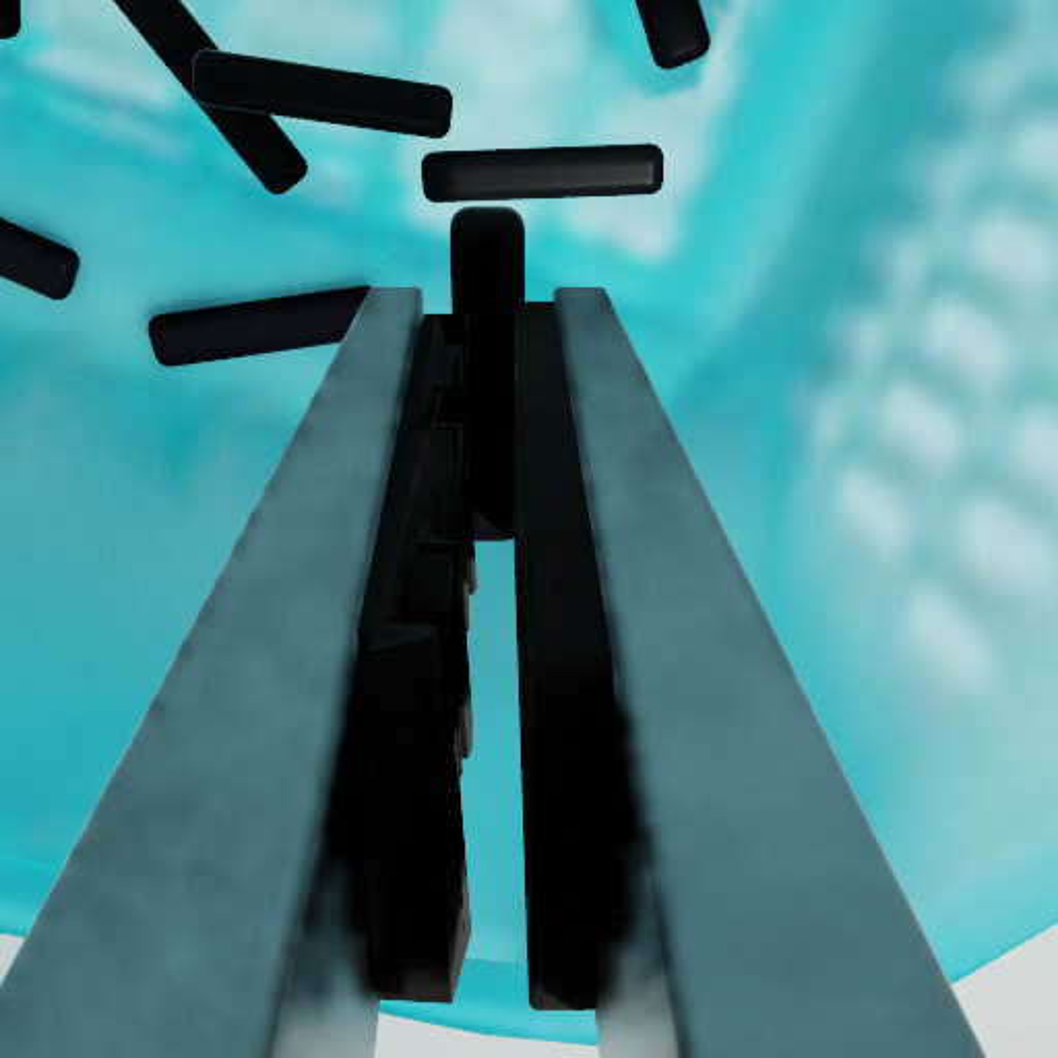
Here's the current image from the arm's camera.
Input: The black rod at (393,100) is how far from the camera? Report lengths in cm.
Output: Approx. 11.5 cm
